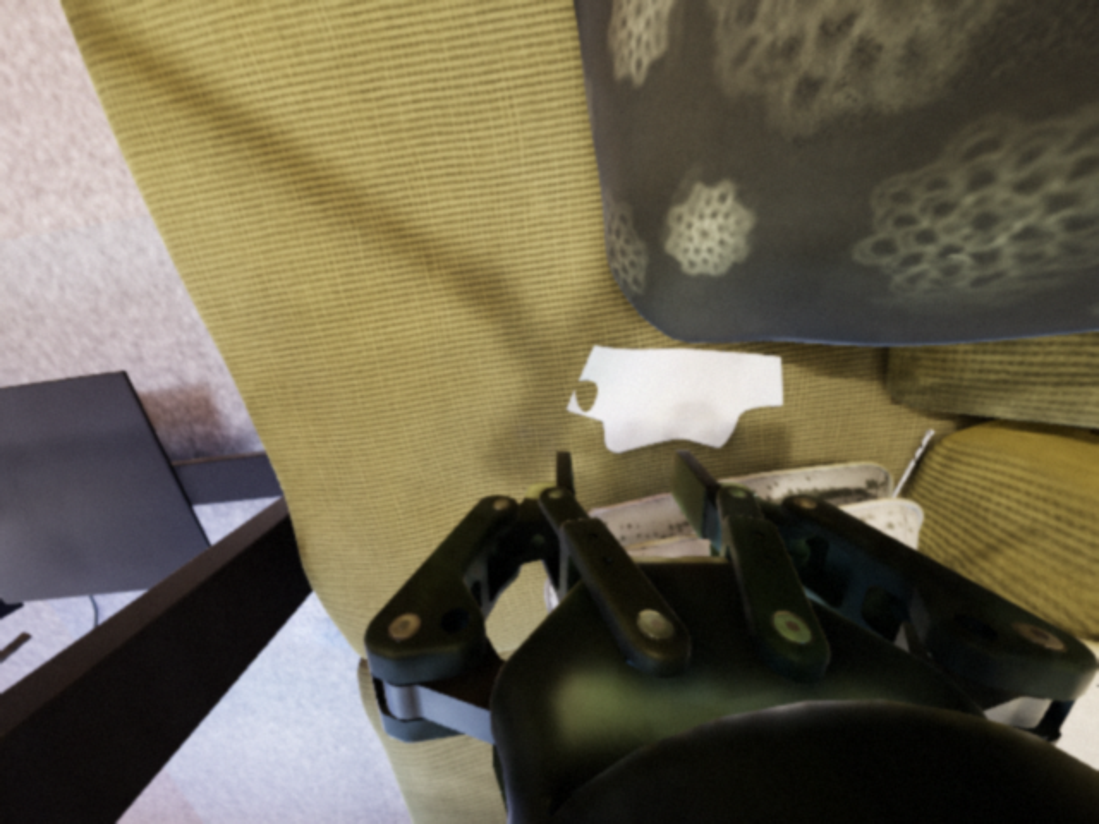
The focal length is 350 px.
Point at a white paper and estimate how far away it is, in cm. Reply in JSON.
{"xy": [668, 409], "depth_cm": 31.6}
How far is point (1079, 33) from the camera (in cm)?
9.6
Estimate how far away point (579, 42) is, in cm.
24.1
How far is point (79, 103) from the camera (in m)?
0.593
